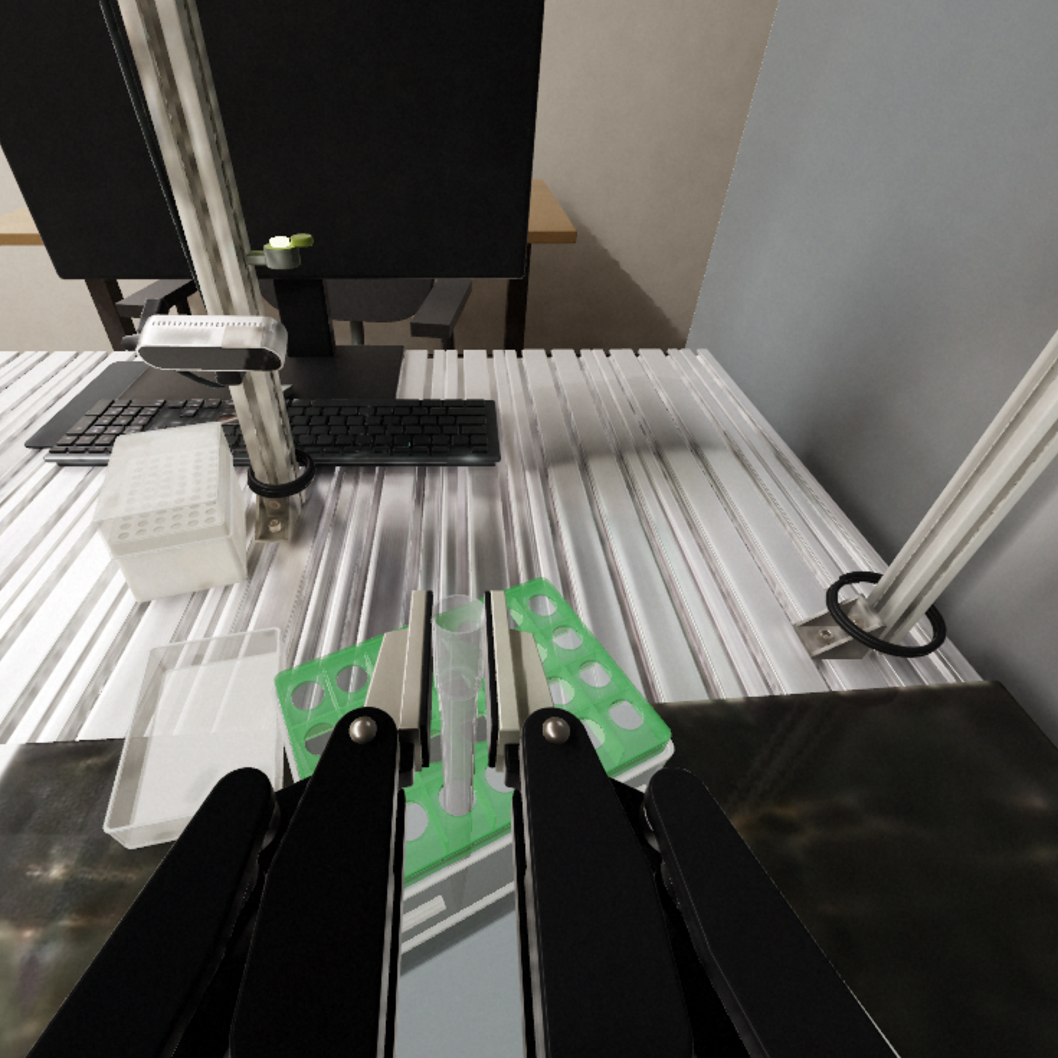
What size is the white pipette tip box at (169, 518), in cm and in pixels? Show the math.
Physical span ≈ 13.5 cm
Opposite edges: (152, 430), (185, 592)
Apparent span = √((185 − 152)² + (592 − 430)²) = 165 px
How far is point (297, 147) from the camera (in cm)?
56.5
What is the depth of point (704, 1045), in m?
0.087
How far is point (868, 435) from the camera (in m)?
0.487
